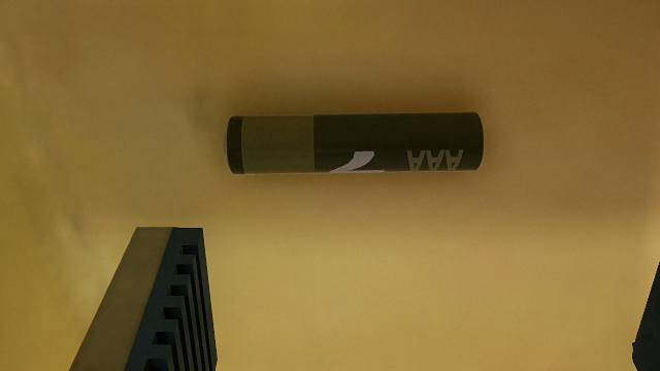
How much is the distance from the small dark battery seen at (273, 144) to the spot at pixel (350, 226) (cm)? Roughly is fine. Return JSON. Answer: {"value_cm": 3}
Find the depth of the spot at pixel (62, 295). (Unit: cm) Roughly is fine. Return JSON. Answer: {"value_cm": 14}
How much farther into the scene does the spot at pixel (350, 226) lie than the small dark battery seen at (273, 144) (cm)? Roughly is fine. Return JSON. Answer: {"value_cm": 2}
